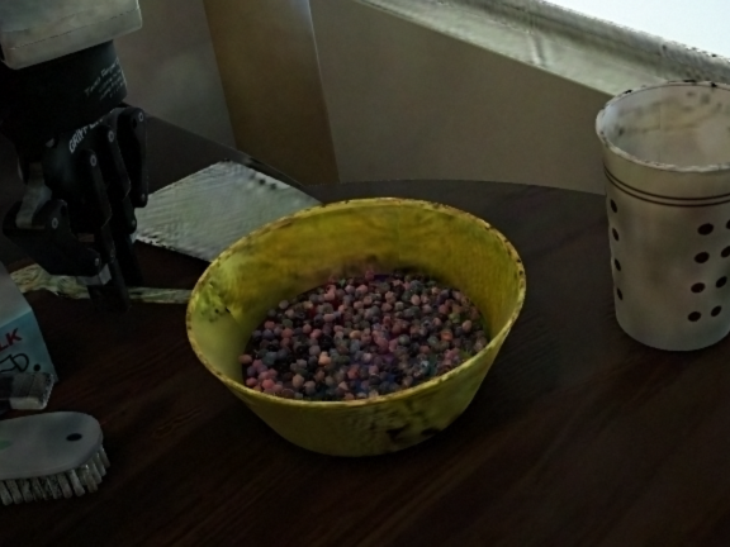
[INFO] range to the colourful beads at <327, 303>: 61.0 centimetres
[INFO] measured depth of the point at <645, 184>: 52.4 centimetres
[INFO] the point at <558, 101> vs the yellow bowl at <370, 242> depth delta: 72.1 centimetres
[INFO] d(the yellow bowl at <370, 242>, the white patterned cup at <686, 196>): 18.8 centimetres
[INFO] depth of the white patterned cup at <686, 196>: 51.7 centimetres
[INFO] the point at <188, 27> camera range: 202.3 centimetres
[INFO] the point at <306, 199> depth (from camera): 75.4 centimetres
[INFO] point-to-point distance the colourful beads at <327, 303>–the point at <306, 199>: 16.1 centimetres
